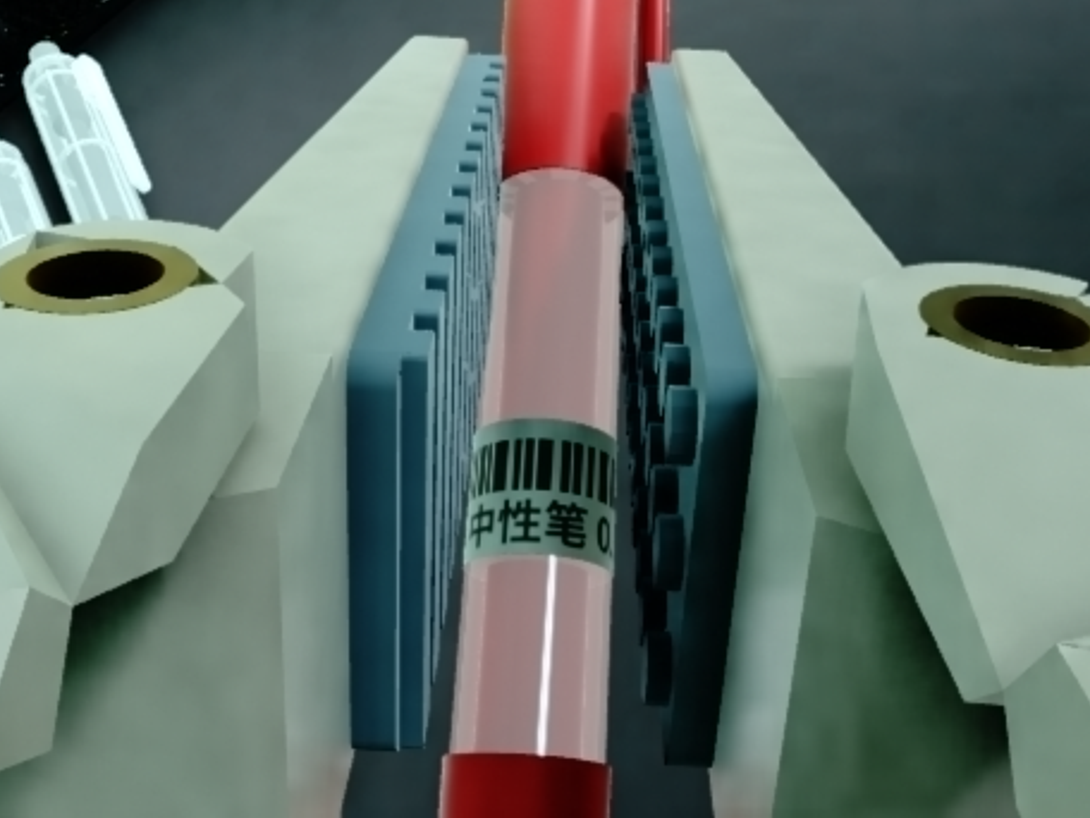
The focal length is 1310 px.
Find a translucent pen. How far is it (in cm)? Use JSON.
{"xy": [92, 185], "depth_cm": 21.7}
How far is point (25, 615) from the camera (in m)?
0.025
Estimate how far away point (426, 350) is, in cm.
5.0
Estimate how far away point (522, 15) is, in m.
0.106
